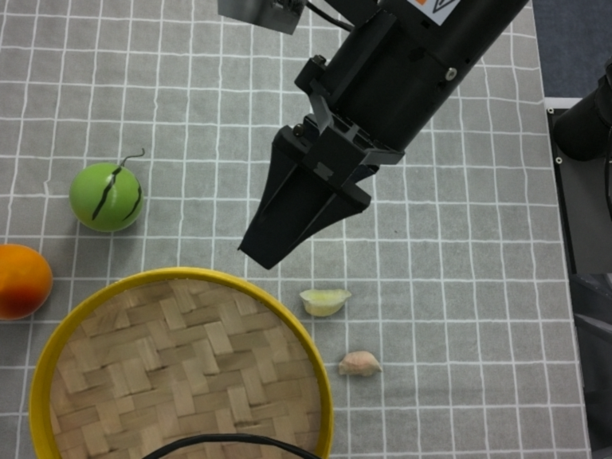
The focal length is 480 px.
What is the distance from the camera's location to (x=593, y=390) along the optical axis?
73.9cm

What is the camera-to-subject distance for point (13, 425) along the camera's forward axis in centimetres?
50.1

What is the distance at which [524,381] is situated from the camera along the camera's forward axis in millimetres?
554

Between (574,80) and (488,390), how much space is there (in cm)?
133.7

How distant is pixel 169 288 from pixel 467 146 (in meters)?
0.428

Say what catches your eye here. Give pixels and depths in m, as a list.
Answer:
- pinkish dumpling (361, 366): 0.524 m
- green toy watermelon (111, 205): 0.493 m
- pale yellow green dumpling (313, 298): 0.531 m

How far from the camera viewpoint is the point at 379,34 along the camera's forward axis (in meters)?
0.217

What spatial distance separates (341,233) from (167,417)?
28.8 centimetres

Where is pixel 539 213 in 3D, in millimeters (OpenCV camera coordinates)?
(291, -20, 601)

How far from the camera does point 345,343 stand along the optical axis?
1.798ft

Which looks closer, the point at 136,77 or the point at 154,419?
the point at 154,419

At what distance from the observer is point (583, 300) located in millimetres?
760

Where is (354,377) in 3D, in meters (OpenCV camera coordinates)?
(0.054, 0.165, 0.539)

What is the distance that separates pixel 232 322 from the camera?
358 mm

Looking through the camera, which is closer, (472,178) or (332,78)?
(332,78)

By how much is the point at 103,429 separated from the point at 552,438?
1.554ft

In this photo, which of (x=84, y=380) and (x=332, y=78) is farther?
(x=84, y=380)

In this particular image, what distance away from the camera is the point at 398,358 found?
547 mm
